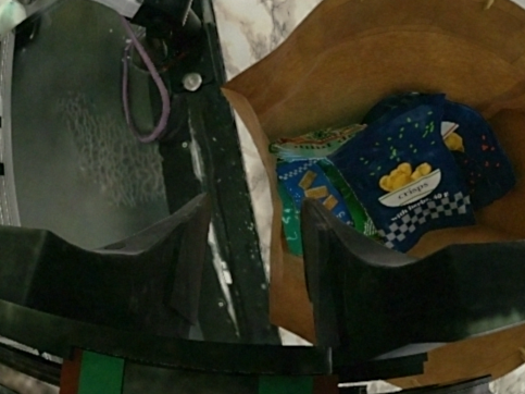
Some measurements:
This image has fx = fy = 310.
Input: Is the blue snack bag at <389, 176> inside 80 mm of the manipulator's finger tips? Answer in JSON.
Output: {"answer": false}
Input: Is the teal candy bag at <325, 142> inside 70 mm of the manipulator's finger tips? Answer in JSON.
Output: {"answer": false}
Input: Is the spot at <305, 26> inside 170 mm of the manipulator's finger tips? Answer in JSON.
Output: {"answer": true}
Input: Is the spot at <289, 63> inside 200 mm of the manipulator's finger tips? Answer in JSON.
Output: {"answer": true}
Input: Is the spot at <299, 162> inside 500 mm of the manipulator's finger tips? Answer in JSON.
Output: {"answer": true}
